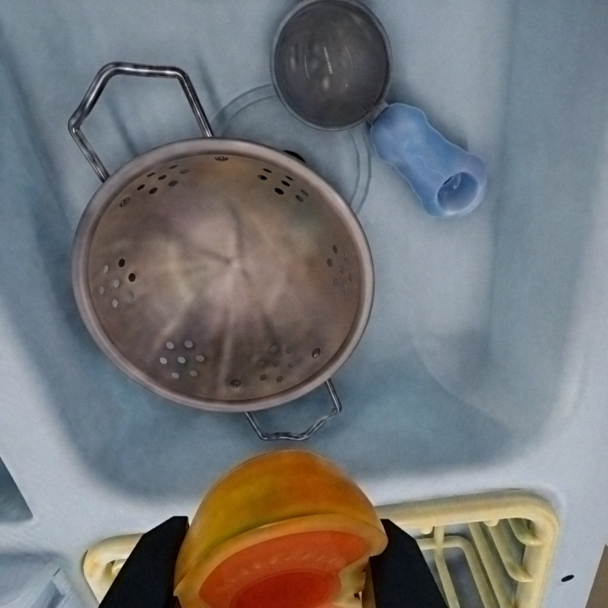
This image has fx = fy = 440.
### Estimate the straight-line distance from the gripper tips to the metal colander at <189, 245>. Report lengths in centimetres.
11

### What is the fingertip distance to the yellow basket at <540, 536> in centimetres?
12

